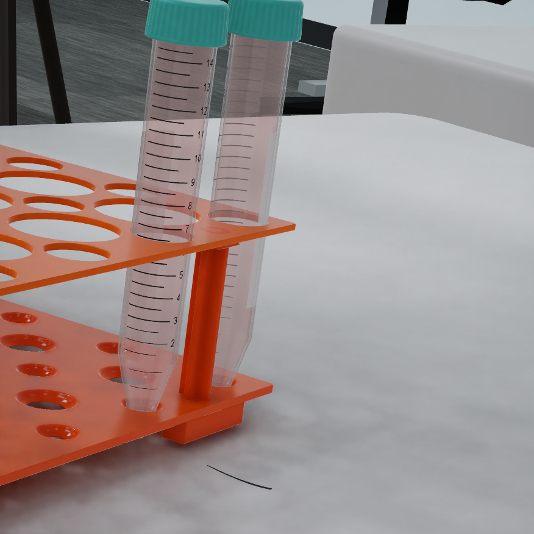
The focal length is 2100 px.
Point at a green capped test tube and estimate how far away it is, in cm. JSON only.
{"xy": [248, 149], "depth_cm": 57.1}
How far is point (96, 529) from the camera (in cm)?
50.0
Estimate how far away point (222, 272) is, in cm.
56.6
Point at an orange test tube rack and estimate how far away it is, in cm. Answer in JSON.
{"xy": [25, 445], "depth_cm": 52.1}
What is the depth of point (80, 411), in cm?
55.2
